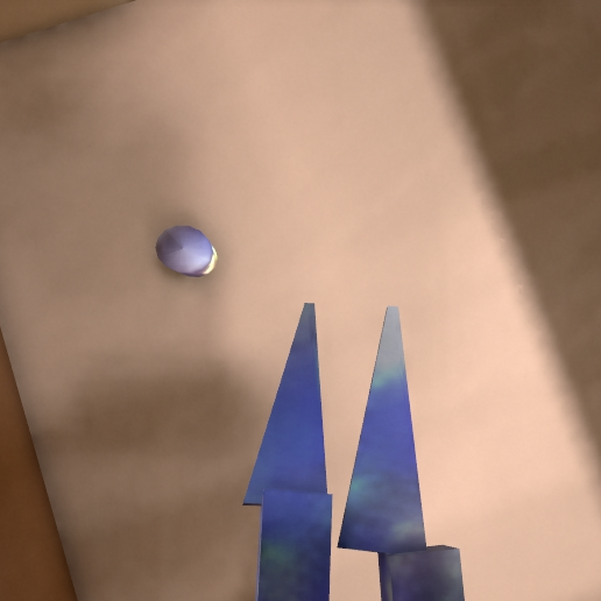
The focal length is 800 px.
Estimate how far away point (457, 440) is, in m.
0.263
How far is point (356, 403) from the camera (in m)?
0.265
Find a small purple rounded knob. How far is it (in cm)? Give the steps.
Location: (193, 257)
Opposite edges: (164, 230), (207, 273)
Apparent size = √((207 − 164)² + (273 − 230)²) = 61 px
Actual size ≈ 1.9 cm
Depth = focal length × actual size ÷ apparent size = 800 × 1.9 ÷ 61 = 24.9 cm
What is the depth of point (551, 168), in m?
0.278
